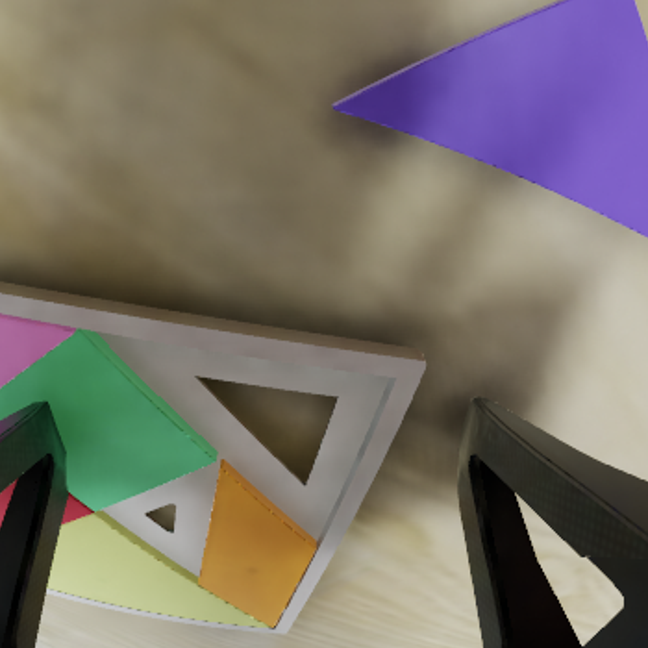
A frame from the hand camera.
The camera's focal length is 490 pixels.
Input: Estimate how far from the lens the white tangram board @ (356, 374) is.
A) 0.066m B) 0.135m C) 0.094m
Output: C) 0.094m
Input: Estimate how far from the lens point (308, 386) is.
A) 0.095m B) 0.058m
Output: A) 0.095m
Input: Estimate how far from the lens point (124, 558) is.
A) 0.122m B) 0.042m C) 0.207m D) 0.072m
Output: A) 0.122m
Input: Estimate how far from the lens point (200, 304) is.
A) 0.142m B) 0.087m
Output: B) 0.087m
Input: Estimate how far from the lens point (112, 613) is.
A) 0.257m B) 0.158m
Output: B) 0.158m
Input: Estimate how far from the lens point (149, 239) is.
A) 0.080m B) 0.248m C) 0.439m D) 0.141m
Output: A) 0.080m
